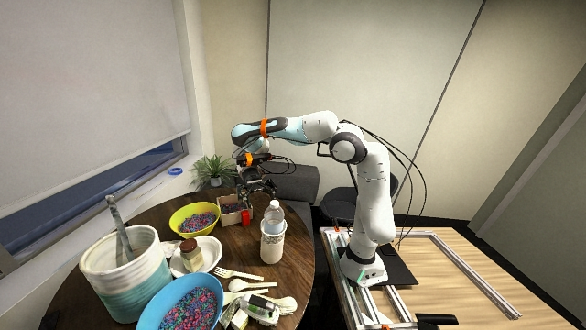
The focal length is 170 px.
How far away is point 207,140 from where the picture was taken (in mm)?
1807

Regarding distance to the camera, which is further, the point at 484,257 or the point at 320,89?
the point at 320,89

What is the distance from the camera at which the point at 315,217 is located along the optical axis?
7.543 ft

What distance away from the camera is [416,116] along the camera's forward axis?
181.7 centimetres

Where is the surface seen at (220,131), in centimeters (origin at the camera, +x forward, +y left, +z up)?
(191.9, 82.0, 37.6)

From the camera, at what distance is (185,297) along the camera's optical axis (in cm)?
46.1

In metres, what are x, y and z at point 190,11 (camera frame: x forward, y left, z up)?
(1.331, 0.797, 1.198)

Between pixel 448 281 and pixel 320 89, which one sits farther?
pixel 320 89

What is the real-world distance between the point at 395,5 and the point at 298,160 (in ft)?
5.367

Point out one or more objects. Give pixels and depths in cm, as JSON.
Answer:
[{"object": "blue bowl", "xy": [186, 282], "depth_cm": 46.9}, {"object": "clear plastic water bottle", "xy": [274, 216], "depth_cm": 51.1}, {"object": "light wooden box", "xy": [223, 219], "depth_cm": 70.1}]

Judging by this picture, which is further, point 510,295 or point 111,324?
point 510,295

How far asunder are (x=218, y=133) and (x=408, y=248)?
1985 millimetres

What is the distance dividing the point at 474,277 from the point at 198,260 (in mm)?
1288

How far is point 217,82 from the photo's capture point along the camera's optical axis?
5.599 ft

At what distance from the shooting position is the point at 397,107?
1.780m

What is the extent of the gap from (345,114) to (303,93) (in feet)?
1.635

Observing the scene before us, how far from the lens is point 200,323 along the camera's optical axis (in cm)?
40.9

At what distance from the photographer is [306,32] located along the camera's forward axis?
1.517 metres
